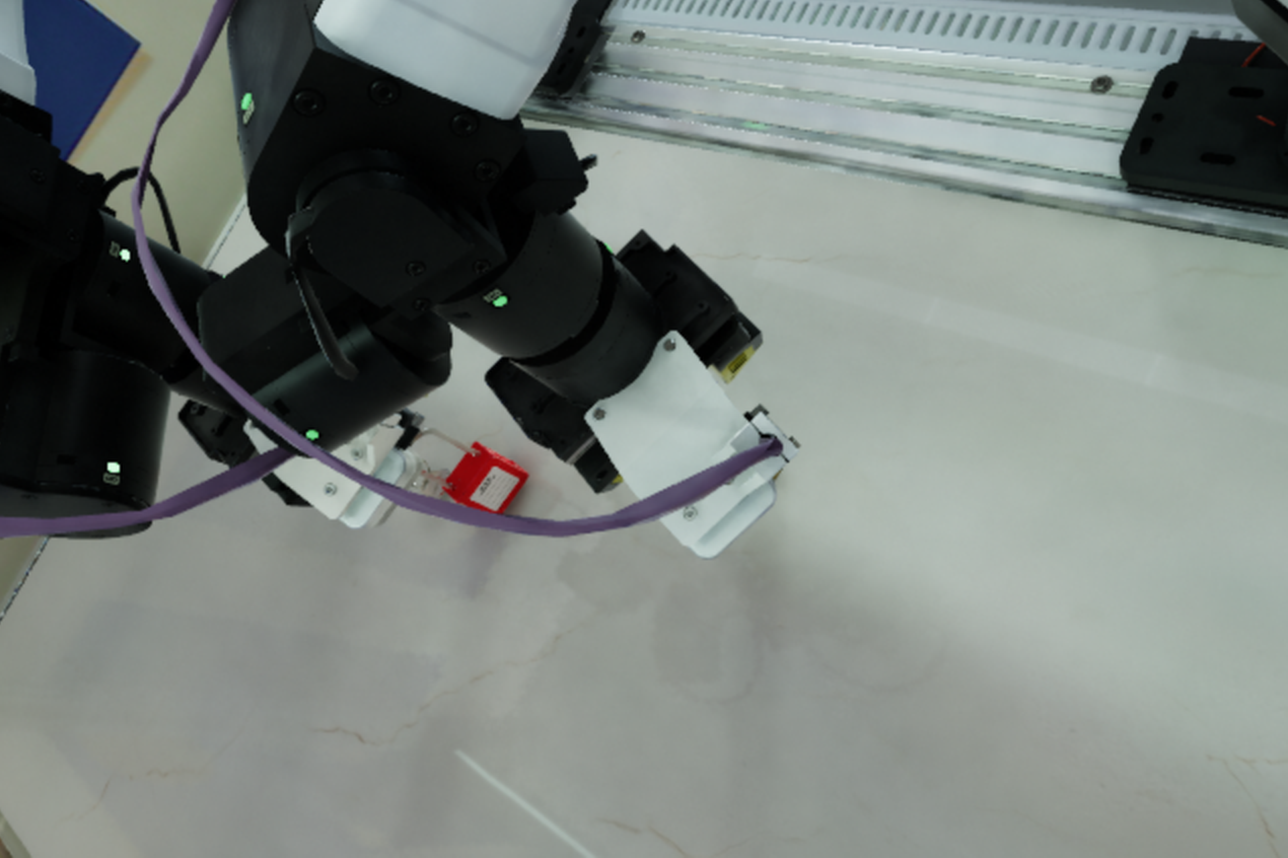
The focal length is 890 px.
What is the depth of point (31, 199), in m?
0.301
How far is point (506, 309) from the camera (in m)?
0.289
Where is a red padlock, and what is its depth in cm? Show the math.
Position in the image: (479, 475)
Endpoints: (450, 495), (479, 442)
Size in pixels = √((479 − 450)² + (495 − 442)²) = 60 px
Physical size ≈ 3.9 cm
Depth = focal length × physical size / size in pixels = 890 × 3.9 / 60 = 57.9 cm
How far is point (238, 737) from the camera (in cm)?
65.3
